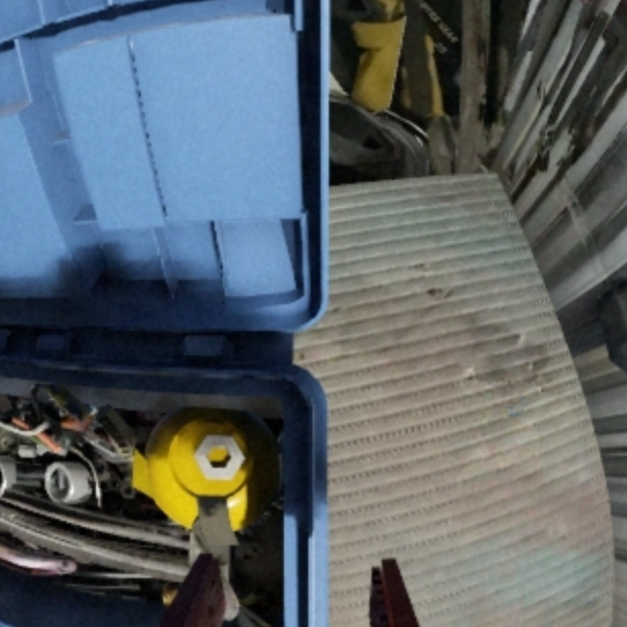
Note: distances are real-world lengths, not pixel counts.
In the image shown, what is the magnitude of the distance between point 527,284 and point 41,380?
33.2 centimetres

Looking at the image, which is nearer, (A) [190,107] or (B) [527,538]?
(A) [190,107]

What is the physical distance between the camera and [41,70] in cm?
11.2

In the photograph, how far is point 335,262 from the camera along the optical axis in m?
0.31

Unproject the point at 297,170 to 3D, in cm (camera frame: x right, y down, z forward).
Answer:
(-0.6, -4.8, 13.4)

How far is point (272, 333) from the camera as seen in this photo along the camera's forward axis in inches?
6.92

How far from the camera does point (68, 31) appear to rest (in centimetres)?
10.4

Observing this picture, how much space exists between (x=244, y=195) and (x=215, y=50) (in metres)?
0.05

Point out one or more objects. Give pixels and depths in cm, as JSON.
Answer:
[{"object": "long grey metal bars", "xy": [19, 523], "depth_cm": 18.5}]

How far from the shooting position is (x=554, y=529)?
9.43 inches

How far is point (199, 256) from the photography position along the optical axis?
0.18m

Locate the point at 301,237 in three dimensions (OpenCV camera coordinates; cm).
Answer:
(-0.5, -2.9, 15.5)

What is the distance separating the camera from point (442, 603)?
0.751 feet

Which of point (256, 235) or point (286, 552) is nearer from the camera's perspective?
point (286, 552)

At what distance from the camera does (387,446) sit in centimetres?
26.6

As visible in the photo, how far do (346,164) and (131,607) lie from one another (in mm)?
548

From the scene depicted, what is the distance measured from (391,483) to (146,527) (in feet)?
0.52

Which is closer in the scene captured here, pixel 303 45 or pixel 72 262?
pixel 303 45
